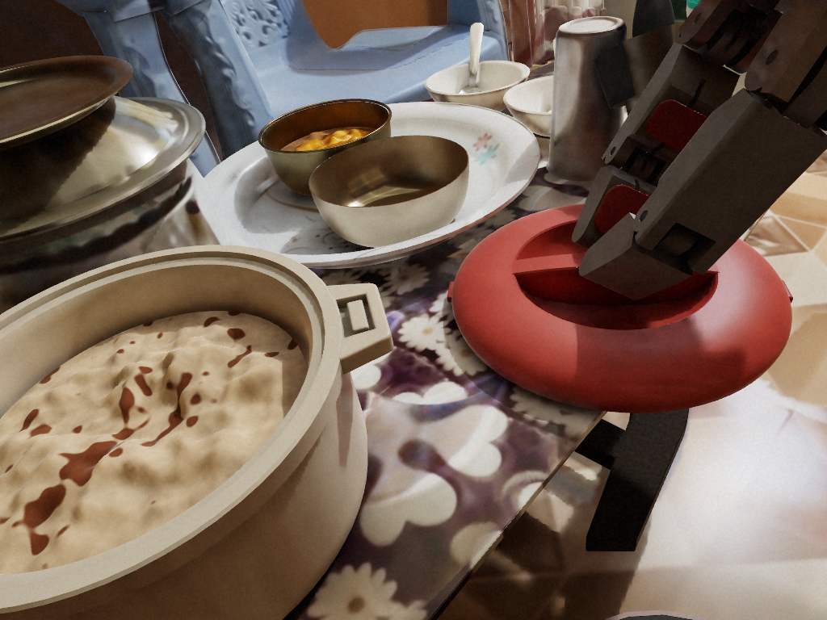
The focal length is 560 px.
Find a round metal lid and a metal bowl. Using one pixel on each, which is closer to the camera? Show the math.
Round metal lid: at (47, 96), depth ≈ 33.8 cm
Metal bowl: at (396, 175), depth ≈ 48.7 cm
Comparison: 33.8 < 48.7
Closer: round metal lid
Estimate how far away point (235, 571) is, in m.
0.186
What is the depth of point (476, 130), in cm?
52.9
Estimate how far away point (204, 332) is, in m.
0.280
